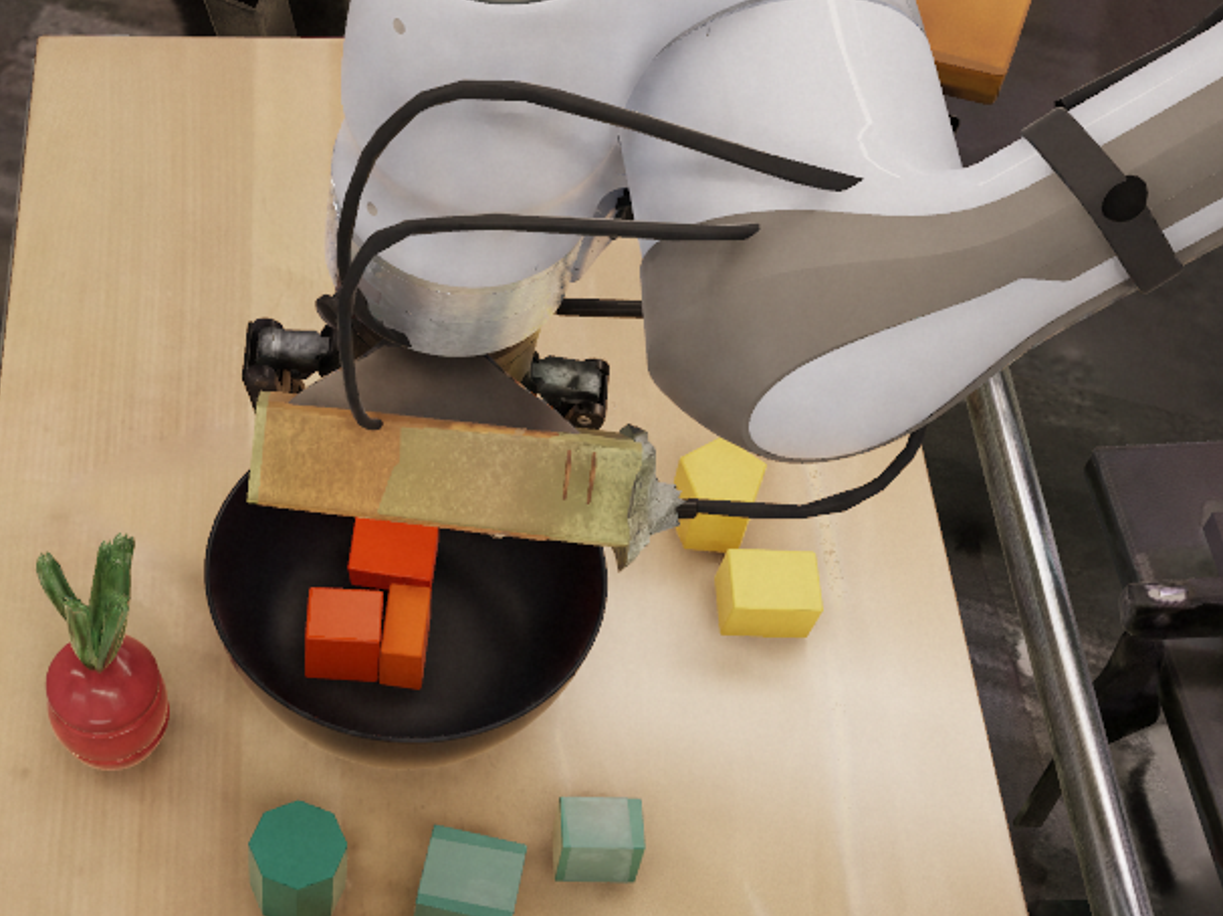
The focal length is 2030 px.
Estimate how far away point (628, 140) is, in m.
0.610
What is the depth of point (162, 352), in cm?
101.4
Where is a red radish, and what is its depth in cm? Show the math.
Pixel: (105, 701)
Opposite edges: (48, 666), (145, 646)
Apparent span = sqrt((145 - 48)^2 + (666 - 646)^2) = 99 px
Real span: about 4.1 cm
Distance = focal length * real span / apparent span = 2030 * 4.1 / 99 = 84.1 cm
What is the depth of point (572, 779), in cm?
87.7
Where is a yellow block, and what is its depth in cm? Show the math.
Pixel: (751, 596)
Opposite edges: (716, 593), (821, 593)
Apparent span = 821 - 716 = 105 px
Real span: about 4.8 cm
Distance = focal length * real span / apparent span = 2030 * 4.8 / 105 = 92.8 cm
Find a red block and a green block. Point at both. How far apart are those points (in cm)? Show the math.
Red block: at (338, 654), depth: about 88.2 cm
Green block: at (477, 890), depth: about 81.5 cm
Difference in the image plane: about 10.7 cm
Depth difference = 88.2 - 81.5 = 6.7 cm
Total distance = sqrt(difference in the image plane^2 + depth difference^2) = sqrt(10.7^2 + 6.7^2) = 12.6 cm
